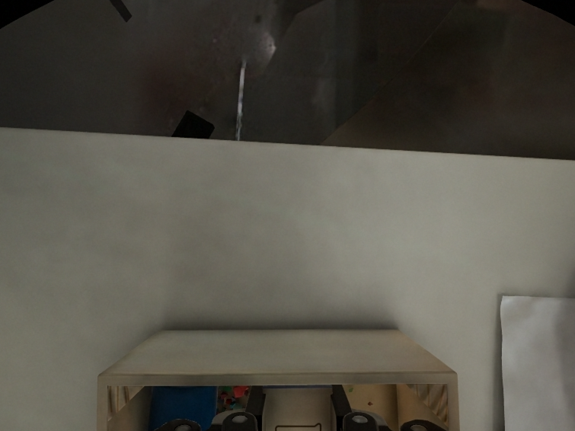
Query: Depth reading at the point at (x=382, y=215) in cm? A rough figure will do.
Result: roughly 19 cm
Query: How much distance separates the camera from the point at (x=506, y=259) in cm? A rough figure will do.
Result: roughly 19 cm
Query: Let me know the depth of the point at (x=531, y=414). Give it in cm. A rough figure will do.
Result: roughly 18 cm
